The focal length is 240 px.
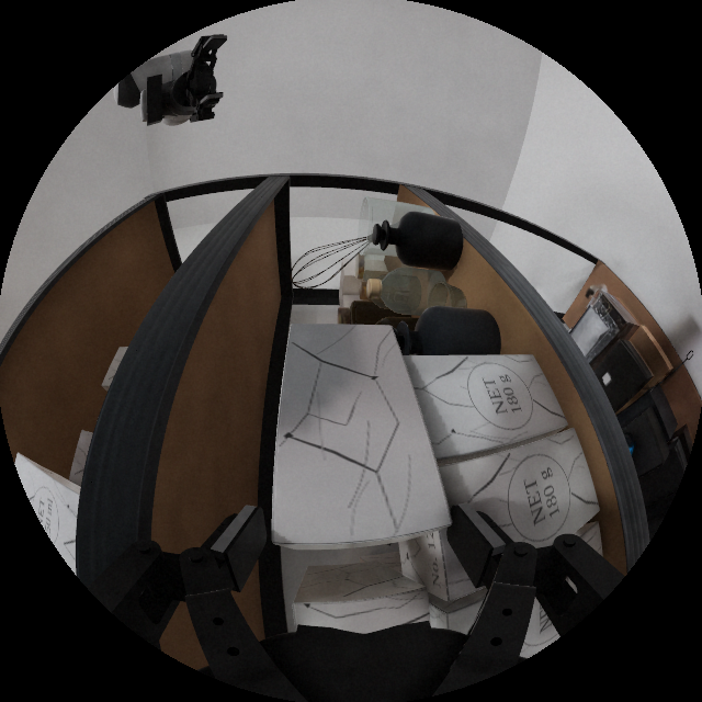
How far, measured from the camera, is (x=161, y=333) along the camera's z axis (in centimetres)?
12.8

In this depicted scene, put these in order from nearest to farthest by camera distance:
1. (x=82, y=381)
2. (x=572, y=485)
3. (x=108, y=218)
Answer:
1. (x=572, y=485)
2. (x=82, y=381)
3. (x=108, y=218)

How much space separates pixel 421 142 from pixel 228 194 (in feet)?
4.196

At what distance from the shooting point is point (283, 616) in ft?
0.791

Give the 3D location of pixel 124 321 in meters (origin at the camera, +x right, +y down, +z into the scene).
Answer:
(-0.572, -0.073, 0.428)

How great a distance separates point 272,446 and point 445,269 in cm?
47.2

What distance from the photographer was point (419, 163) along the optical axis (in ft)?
3.944

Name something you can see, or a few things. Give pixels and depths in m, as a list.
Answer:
- white box (372, 429): 0.117 m
- black bottle (412, 229): 0.290 m

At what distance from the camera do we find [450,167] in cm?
120.6

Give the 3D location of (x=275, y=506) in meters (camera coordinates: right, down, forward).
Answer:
(-0.031, 0.064, 0.083)

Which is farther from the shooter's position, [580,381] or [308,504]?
[580,381]

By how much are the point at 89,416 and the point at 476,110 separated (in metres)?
2.219

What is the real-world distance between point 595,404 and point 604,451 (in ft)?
0.142

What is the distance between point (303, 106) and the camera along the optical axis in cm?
87.7

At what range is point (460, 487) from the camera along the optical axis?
0.350 feet

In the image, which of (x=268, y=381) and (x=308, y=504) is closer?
(x=308, y=504)

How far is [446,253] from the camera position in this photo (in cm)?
30.3

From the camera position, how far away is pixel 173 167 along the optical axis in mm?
975
